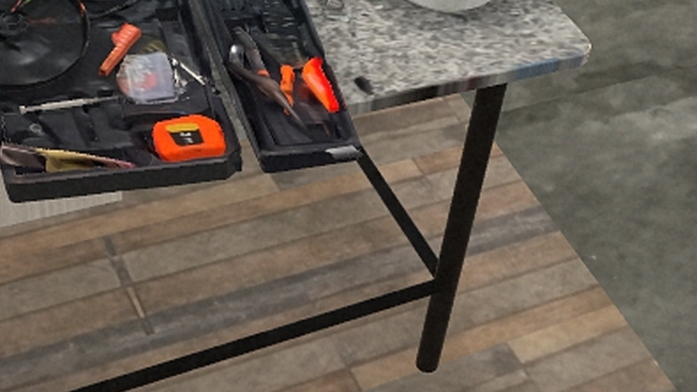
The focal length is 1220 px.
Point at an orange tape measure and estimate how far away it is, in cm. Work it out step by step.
Position in the image: (196, 136)
Edges: (153, 142), (221, 133)
Size in pixels = √((221 - 153)² + (142 - 133)²) = 69 px
True size ≈ 7.2 cm
Distance from the camera = focal length · true size / size in pixels = 1220 · 7.2 / 69 = 127.3 cm
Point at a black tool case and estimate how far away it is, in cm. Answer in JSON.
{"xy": [337, 140], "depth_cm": 134.1}
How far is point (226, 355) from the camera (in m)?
1.78
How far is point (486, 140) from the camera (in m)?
1.72
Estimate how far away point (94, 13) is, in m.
1.41
